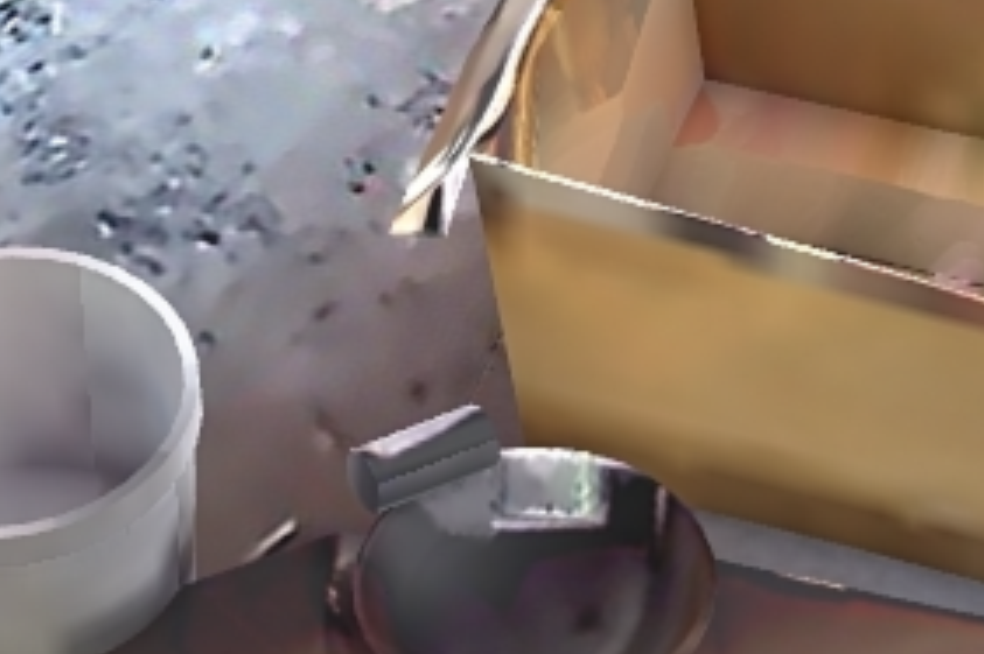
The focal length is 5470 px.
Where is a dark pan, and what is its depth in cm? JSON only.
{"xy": [583, 550], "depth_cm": 388.2}
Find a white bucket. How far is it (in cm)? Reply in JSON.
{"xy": [43, 421], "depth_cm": 401.1}
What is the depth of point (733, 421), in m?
4.056
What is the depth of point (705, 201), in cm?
435.0
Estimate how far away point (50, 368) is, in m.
3.976
